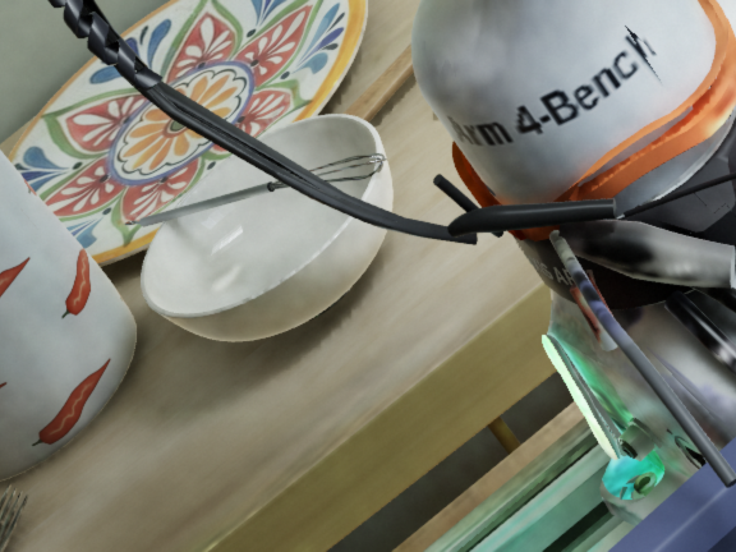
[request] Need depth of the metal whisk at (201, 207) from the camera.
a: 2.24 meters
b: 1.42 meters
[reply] b
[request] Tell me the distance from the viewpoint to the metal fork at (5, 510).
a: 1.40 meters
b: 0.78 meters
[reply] a
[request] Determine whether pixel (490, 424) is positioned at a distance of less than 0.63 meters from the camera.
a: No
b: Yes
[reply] a
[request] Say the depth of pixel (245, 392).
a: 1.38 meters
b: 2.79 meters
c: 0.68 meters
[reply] a
